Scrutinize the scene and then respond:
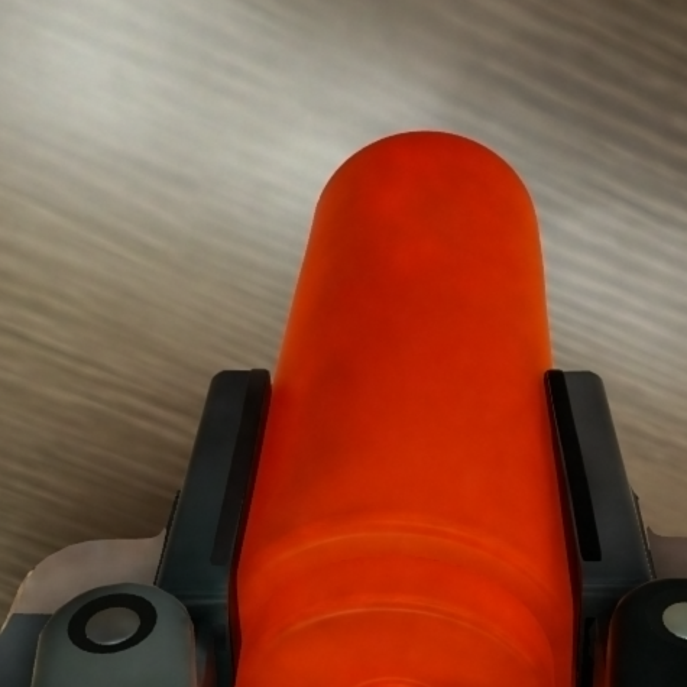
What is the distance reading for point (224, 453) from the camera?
0.381ft

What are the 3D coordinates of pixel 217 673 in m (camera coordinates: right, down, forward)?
(-0.011, 0.029, 0.104)

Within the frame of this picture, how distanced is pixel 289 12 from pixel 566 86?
50mm

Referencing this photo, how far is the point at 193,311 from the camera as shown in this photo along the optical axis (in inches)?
9.05

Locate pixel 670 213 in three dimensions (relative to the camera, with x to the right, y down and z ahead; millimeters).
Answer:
(61, -24, 213)

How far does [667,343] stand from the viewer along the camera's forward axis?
0.746 feet

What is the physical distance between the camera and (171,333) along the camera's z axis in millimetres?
233

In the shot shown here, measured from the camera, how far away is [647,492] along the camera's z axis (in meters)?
0.246

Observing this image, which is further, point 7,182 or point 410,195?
point 7,182

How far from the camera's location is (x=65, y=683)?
0.284 feet

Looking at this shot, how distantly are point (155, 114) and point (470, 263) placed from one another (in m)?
0.092

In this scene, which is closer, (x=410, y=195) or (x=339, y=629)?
(x=339, y=629)

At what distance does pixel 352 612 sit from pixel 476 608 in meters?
0.010

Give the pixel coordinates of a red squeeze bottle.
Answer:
(425, 605)

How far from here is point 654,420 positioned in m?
0.237

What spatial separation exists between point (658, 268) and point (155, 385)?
10.3cm

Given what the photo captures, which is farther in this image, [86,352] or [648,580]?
[86,352]

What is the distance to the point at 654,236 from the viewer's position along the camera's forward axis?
216 millimetres
